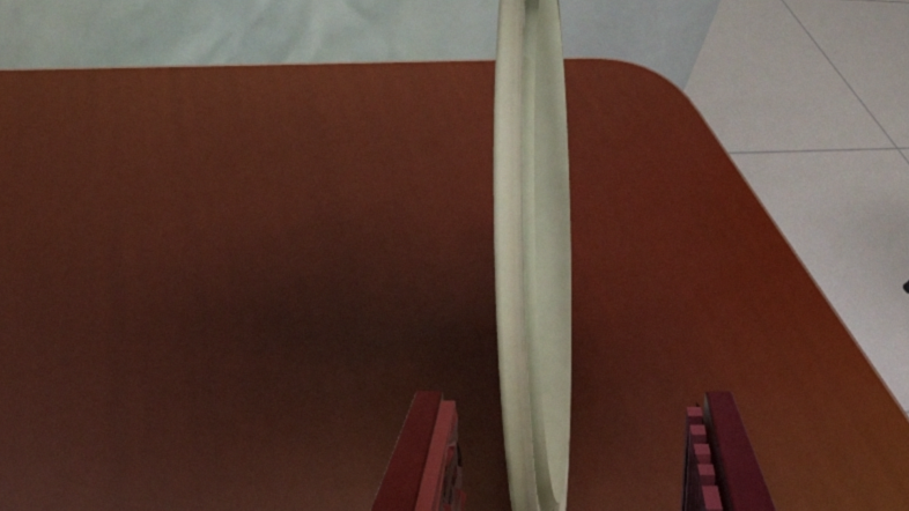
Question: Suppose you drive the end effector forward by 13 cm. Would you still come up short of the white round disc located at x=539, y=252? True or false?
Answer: false

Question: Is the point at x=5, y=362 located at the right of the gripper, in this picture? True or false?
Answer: false

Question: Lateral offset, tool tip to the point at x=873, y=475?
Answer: right: 4.8 in

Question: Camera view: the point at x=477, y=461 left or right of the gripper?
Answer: left

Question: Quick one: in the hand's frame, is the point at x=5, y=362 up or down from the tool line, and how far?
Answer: down: 3.3 in

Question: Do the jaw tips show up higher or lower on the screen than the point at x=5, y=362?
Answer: lower

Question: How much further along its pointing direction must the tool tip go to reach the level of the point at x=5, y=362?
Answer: ~5.7 in

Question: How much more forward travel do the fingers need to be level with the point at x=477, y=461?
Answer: ~5.7 in

